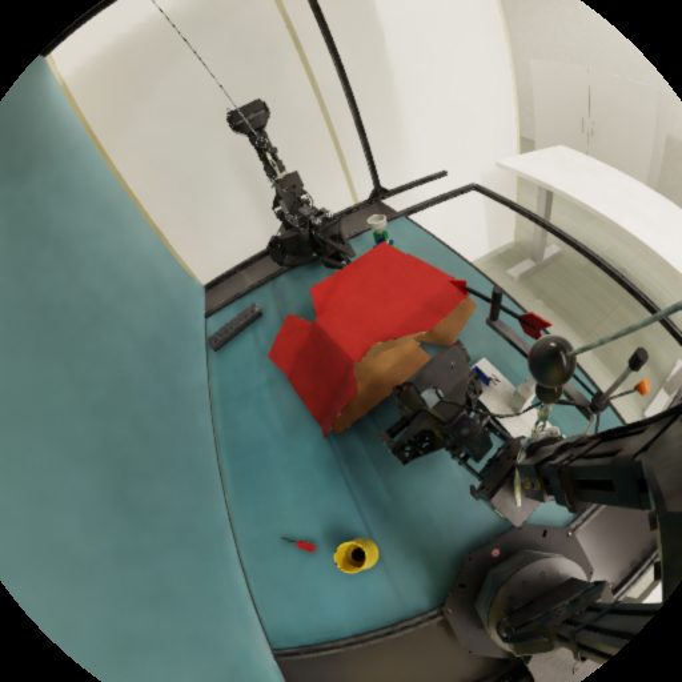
Work out how far the black usb hub at pixel 253,316 is from the yellow hollow cylinder at pixel 353,552. Report lengths in m. Leave out the unit.
0.580
What's the depth of the yellow hollow cylinder at pixel 353,552 in this frame (m)? Leave out the unit.
0.337
From where this photo was taken, how far away is the rotor at pixel 642,357 (m)? Leave out the unit.
0.141
quick check: the black usb hub at pixel 253,316 or the vane at pixel 526,321 closer to cam?
vane
How much is the distance from the box at pixel 401,311 to the rotor at pixel 642,357 (m)? Leave out the unit.
0.374
please estimate depth for the spot at 406,517
Report lengths in m. Leave out the unit.
0.362
